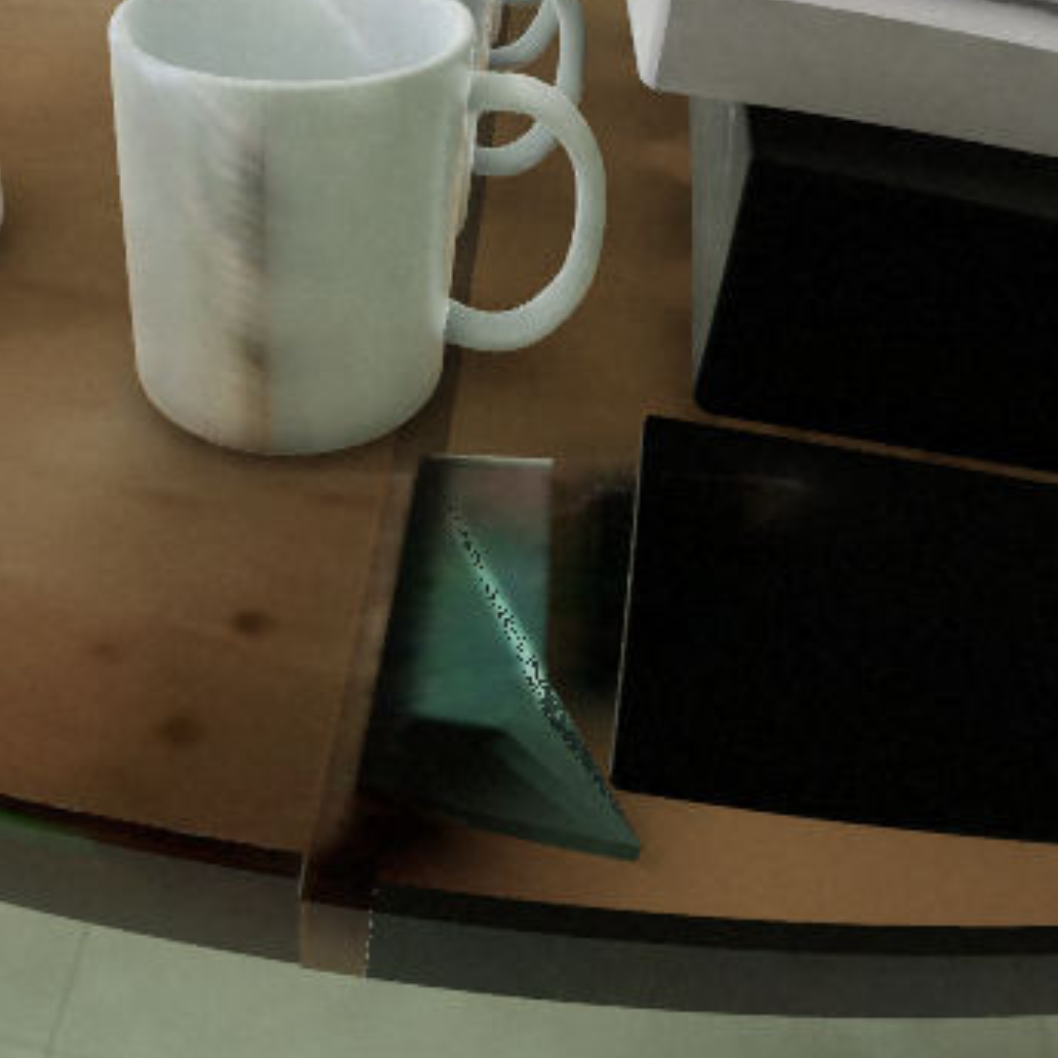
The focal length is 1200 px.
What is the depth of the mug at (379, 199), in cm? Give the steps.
True span ≈ 11.2 cm
Endpoints: (123, 219), (605, 182)
Span in the image = √((605 - 123)² + (219 - 182)²) = 483 px
Distance from the camera = focal length × true span / span in the image = 1200 × 11.2 / 483 = 27.8 cm
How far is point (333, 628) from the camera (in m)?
0.248
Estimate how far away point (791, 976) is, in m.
0.194
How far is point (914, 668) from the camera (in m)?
0.234
